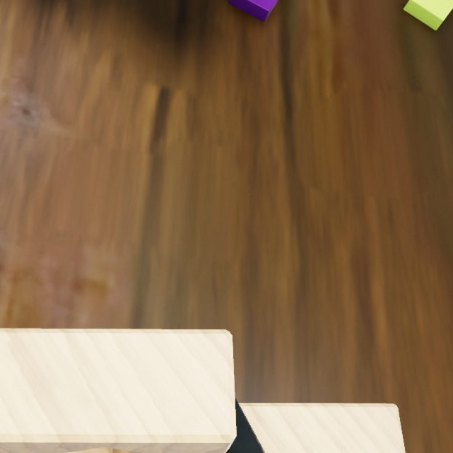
sideways + vertical offset from gripper axis to the purple square block near 258,0
a. left 6.4 cm / up 1.2 cm
b. right 6.4 cm / up 1.2 cm
b.
sideways + vertical offset from gripper axis to the lime rectangular block near 436,1
a. left 19.1 cm / up 0.4 cm
b. right 19.1 cm / up 0.4 cm
b.
The purple square block near 258,0 — how far ahead of the fingertips along the approach axis?
a. 15.8 cm
b. 7.5 cm
c. 33.3 cm
c.
